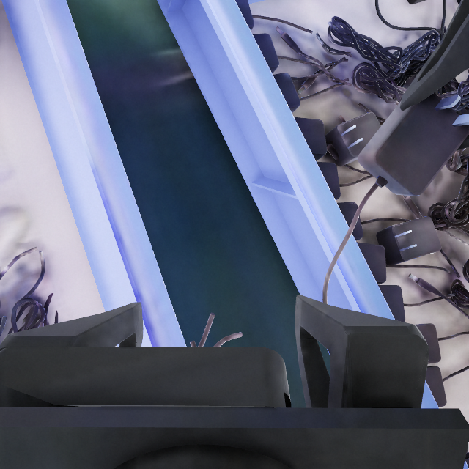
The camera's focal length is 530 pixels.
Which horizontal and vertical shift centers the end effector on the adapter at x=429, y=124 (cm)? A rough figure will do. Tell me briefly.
Just 10 centimeters to the right and 6 centimeters up.

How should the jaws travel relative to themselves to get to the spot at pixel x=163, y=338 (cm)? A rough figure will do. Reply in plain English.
To get to the spot at pixel x=163, y=338: 4 centimeters to the left, 7 centimeters down and 9 centimeters forward.

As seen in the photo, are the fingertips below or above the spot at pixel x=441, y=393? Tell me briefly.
In the photo, the fingertips are above the spot at pixel x=441, y=393.

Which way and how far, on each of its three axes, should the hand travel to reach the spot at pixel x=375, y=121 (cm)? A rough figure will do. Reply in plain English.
Should be 14 centimeters to the right, 3 centimeters up and 31 centimeters forward.

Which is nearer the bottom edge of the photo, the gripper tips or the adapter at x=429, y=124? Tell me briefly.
The gripper tips are nearer the bottom of the photo than the adapter at x=429, y=124.

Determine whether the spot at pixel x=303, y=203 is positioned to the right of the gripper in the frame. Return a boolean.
True

